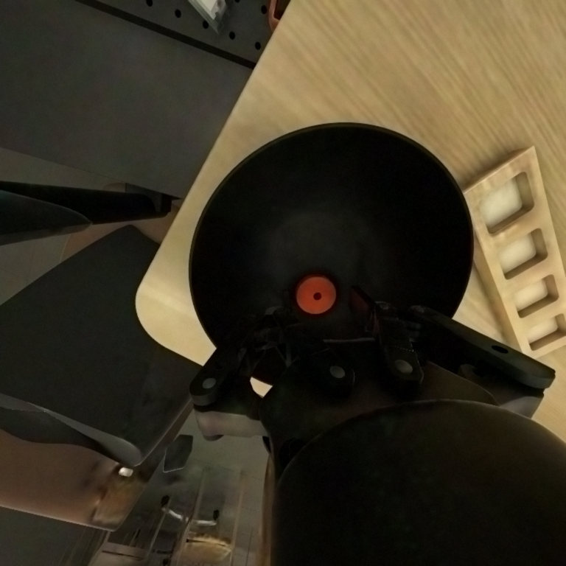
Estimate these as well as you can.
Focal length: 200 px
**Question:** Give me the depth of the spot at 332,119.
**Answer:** 14.2 centimeters

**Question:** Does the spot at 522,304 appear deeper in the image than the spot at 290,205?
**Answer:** yes

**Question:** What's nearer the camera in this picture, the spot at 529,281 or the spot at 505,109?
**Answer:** the spot at 505,109

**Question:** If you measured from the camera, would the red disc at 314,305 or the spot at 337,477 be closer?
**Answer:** the spot at 337,477

